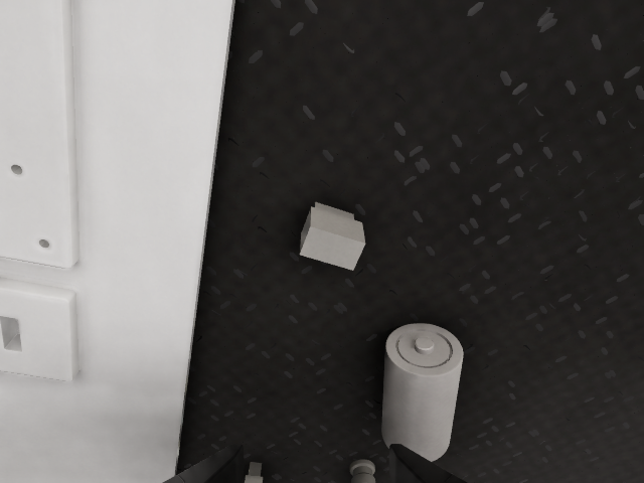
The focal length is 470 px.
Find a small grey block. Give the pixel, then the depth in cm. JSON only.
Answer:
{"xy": [325, 225], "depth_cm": 16.9}

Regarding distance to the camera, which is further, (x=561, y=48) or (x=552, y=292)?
(x=552, y=292)

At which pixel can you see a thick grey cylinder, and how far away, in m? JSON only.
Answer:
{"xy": [421, 424], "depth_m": 0.206}

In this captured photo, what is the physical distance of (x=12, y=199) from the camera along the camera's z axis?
0.172 metres

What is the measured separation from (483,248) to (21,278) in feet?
0.640

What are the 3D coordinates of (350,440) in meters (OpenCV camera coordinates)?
(0.016, 0.110, 0.262)

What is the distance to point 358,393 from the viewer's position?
243 mm

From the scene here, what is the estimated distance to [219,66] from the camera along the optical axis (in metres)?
0.156

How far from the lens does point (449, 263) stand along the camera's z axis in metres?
0.202

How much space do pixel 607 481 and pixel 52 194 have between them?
330 mm

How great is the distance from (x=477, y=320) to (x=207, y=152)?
0.462ft

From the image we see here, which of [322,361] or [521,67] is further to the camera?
[322,361]

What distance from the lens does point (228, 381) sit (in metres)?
0.240

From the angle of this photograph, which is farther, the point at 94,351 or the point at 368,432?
the point at 368,432

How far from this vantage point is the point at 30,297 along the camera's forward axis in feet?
0.638

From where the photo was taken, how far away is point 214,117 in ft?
0.541

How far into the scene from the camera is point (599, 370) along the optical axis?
235 millimetres

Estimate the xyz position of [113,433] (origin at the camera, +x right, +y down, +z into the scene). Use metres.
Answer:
(-0.111, 0.102, 0.250)

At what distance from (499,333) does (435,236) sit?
0.210ft
